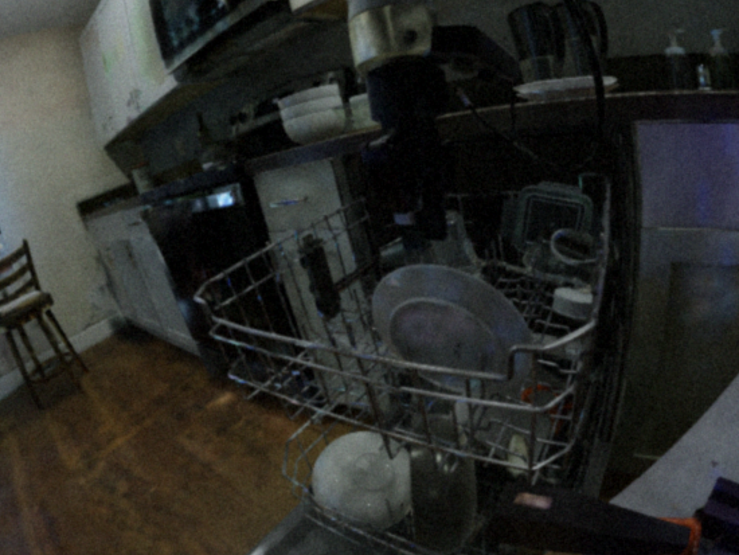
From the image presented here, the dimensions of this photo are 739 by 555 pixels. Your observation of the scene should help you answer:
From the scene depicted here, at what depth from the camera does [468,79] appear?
1.149m

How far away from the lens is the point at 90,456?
1281mm

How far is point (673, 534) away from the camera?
4.32 inches

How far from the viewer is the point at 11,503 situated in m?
0.974

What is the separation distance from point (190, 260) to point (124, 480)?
2.904 feet

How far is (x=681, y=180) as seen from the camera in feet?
1.546

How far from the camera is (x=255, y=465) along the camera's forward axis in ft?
3.885

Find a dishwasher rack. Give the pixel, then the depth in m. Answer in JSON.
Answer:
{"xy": [487, 202], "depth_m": 0.757}

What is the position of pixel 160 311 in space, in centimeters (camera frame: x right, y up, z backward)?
(-114.2, -19.1, -196.1)

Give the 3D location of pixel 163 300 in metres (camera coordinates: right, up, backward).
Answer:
(-1.076, -0.126, -1.878)

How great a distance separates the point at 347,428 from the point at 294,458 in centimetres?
21.1

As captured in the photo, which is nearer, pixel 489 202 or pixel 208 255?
pixel 489 202

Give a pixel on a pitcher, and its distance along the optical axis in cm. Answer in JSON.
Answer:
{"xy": [543, 36], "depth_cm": 80.4}

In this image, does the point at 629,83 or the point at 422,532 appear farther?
the point at 629,83

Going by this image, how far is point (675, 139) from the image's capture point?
0.452 meters

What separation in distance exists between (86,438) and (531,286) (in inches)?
78.80

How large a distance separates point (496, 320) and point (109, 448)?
66.94 inches

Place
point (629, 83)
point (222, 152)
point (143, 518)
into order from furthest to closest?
1. point (222, 152)
2. point (143, 518)
3. point (629, 83)

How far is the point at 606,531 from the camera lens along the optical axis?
122 mm
